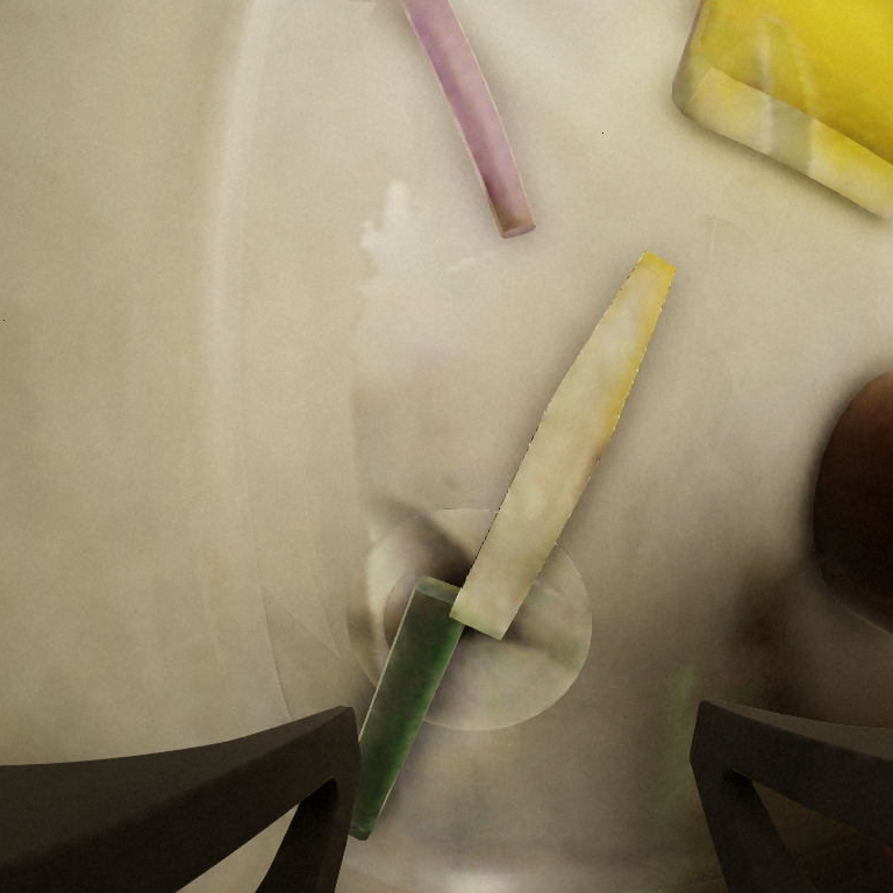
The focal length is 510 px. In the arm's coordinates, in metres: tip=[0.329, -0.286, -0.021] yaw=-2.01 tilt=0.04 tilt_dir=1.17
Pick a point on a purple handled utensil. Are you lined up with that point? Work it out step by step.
Purple handled utensil: at (515, 208)
Going straight down, the gripper lands at: (526, 635)
Offset right in the picture ≈ -0.003 m
Offset up in the picture ≈ 0.108 m
Picture right, in the arm's axes = (cos(yaw), sin(yaw)) = (cos(-2.01), sin(-2.01)) = (-0.425, -0.905)
Picture up, in the arm's axes = (-sin(yaw), cos(yaw)) = (0.905, -0.425)
Move = offset right * picture right + offset up * picture up = -0.003 * (-0.425, -0.905) + 0.108 * (0.905, -0.425) = (0.099, -0.043) m
Goal = tip + move = (0.329, -0.286) + (0.099, -0.043) = (0.428, -0.329) m
Length of the move = sqrt(0.099^2 + (-0.043)^2) = 0.108 m
Lined up (within 0.02 m)? 0.108 >= 0.02, so no
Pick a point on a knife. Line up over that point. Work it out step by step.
Knife: at (601, 394)
Going straight down, the gripper lands at: (526, 635)
Offset right in the picture ≈ 0.013 m
Offset up in the picture ≈ 0.061 m
Picture right, in the arm's axes = (cos(yaw), sin(yaw)) = (cos(-2.01), sin(-2.01)) = (-0.425, -0.905)
Picture up, in the arm's axes = (-sin(yaw), cos(yaw)) = (0.905, -0.425)
Move = offset right * picture right + offset up * picture up = 0.013 * (-0.425, -0.905) + 0.061 * (0.905, -0.425) = (0.050, -0.038) m
Goal = tip + move = (0.329, -0.286) + (0.050, -0.038) = (0.379, -0.324) m
Length of the move = sqrt(0.050^2 + (-0.038)^2) = 0.063 m
Lined up already (within 0.02 m)? 0.063 >= 0.02, so no
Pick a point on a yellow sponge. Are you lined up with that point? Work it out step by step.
Yellow sponge: at (847, 85)
Going straight down, the gripper lands at: (526, 635)
Offset right in the picture ≈ 0.086 m
Offset up in the picture ≈ 0.148 m
Picture right, in the arm's axes = (cos(yaw), sin(yaw)) = (cos(-2.01), sin(-2.01)) = (-0.425, -0.905)
Picture up, in the arm's axes = (-sin(yaw), cos(yaw)) = (0.905, -0.425)
Move = offset right * picture right + offset up * picture up = 0.086 * (-0.425, -0.905) + 0.148 * (0.905, -0.425) = (0.097, -0.141) m
Goal = tip + move = (0.329, -0.286) + (0.097, -0.141) = (0.426, -0.427) m
Length of the move = sqrt(0.097^2 + (-0.141)^2) = 0.171 m
Lined up (within 0.02 m)? 0.171 >= 0.02, so no
